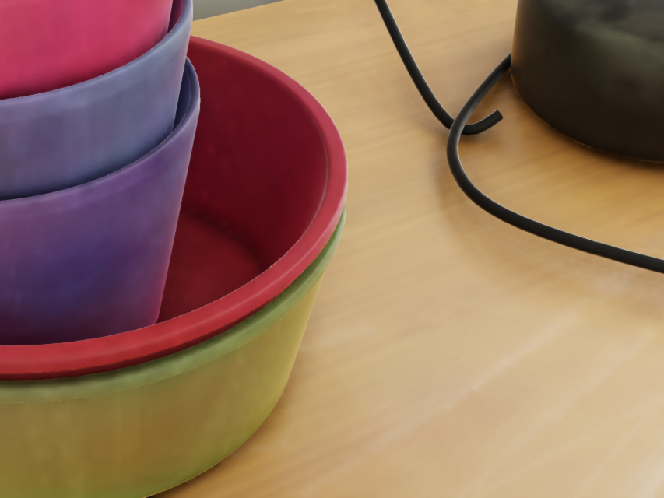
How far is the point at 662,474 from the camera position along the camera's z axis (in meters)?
0.222

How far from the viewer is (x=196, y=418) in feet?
0.638

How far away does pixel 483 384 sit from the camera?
0.241 meters

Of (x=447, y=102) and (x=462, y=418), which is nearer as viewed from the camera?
(x=462, y=418)

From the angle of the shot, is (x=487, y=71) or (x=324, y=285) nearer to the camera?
(x=324, y=285)

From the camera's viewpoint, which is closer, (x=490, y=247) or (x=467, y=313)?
(x=467, y=313)

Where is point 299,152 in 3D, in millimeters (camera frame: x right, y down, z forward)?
(-7, -22, 233)

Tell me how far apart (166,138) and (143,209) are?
1.4 cm

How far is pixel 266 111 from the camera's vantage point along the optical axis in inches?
9.56

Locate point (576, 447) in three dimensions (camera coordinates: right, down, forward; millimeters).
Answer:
(54, 44, 227)

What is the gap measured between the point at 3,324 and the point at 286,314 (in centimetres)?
5.4

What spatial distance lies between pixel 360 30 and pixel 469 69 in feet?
0.149

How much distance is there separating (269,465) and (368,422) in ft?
0.083

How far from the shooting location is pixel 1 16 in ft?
0.494

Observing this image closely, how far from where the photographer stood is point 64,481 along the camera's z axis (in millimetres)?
195

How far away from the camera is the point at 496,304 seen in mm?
263

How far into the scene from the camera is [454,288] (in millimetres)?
267
